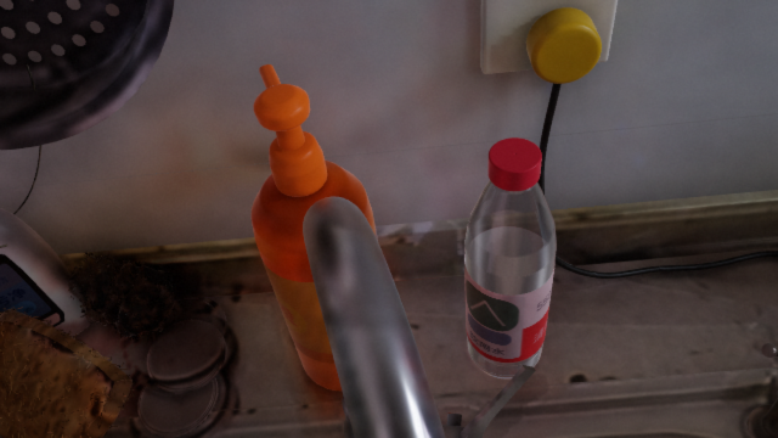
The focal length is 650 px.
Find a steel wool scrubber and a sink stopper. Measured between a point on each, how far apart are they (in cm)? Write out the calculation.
Steel wool scrubber: pixel (120, 295), depth ≈ 54.9 cm
Sink stopper: pixel (178, 419), depth ≈ 51.5 cm
Gap in the image plane ≈ 11.2 cm
Depth gap = 54.9 - 51.5 = 3.4 cm
Straight-line distance = √(gap in the image plane² + depth gap²) = √(11.2² + 3.4²) = 11.7 cm
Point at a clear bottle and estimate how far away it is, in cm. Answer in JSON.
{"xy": [523, 235], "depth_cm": 39.6}
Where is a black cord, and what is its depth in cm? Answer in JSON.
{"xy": [607, 275], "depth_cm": 55.2}
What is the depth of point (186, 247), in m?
0.582
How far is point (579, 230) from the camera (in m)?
0.573
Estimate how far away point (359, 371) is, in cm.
17.6
